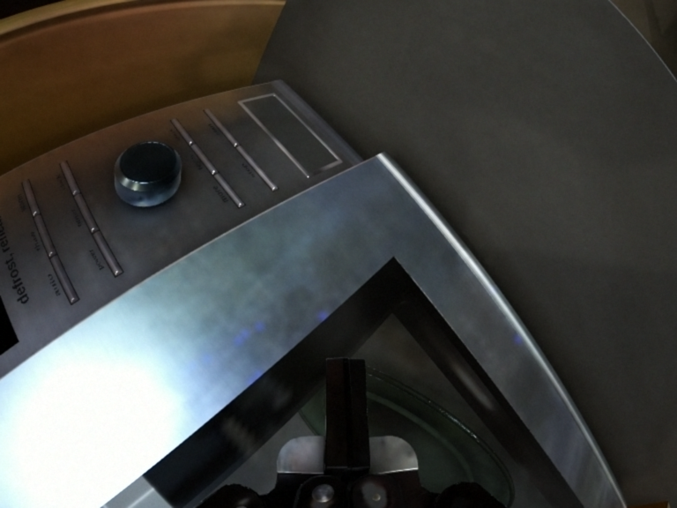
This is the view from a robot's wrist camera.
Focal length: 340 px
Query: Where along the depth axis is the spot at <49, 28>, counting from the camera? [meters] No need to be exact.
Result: Maybe 0.09 m.
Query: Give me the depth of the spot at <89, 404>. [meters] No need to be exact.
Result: 0.07 m, roughly.
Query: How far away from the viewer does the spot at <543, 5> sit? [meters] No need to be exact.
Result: 0.11 m or so.
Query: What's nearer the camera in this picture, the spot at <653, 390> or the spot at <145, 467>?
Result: The spot at <145, 467>, it seems.
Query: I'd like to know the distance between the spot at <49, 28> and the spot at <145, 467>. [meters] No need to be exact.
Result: They're about 0.19 m apart.
